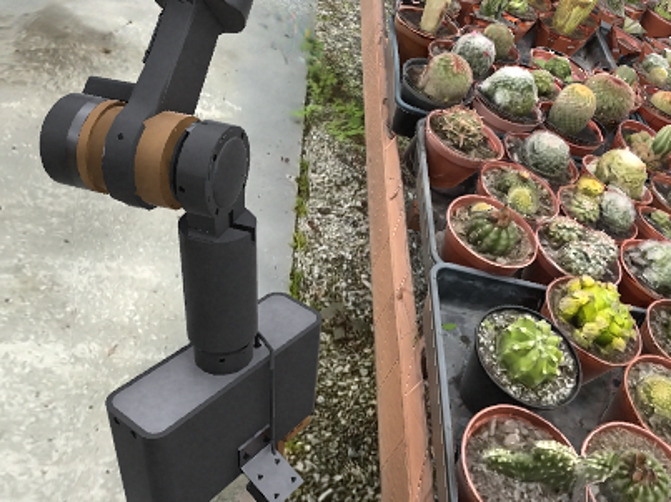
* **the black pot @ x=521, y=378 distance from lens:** 0.55 m
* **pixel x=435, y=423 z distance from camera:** 0.56 m
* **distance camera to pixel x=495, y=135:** 0.81 m
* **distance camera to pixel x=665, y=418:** 0.54 m
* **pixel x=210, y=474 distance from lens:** 0.44 m
